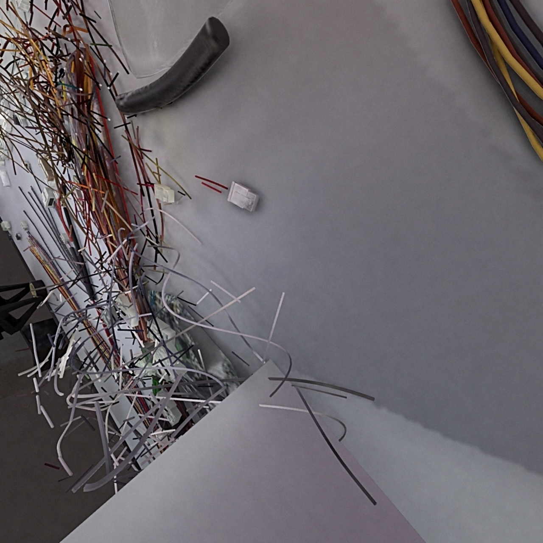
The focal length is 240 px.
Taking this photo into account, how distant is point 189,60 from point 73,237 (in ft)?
1.19

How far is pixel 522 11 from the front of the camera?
9.7 centimetres

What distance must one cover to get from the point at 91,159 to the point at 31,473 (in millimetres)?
2252

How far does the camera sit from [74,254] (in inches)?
16.41

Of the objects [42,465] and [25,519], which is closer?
[25,519]

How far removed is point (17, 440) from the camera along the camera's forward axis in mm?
1536

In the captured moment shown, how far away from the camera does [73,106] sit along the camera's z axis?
29.7 cm

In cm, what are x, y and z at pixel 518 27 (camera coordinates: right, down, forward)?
(10.3, -10.1, 10.0)

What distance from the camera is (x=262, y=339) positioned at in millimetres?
197

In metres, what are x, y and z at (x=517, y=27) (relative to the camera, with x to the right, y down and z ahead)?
(0.102, -0.102, 0.100)

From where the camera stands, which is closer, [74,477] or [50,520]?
[50,520]

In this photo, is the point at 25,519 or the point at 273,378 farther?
the point at 25,519

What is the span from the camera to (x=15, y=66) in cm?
39.9

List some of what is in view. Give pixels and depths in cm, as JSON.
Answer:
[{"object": "connector", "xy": [250, 200], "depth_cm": 18.9}]

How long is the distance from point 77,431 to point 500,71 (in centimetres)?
251.4

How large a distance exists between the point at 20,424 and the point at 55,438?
0.23 m

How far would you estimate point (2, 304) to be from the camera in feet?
1.83

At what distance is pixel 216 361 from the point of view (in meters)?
0.25
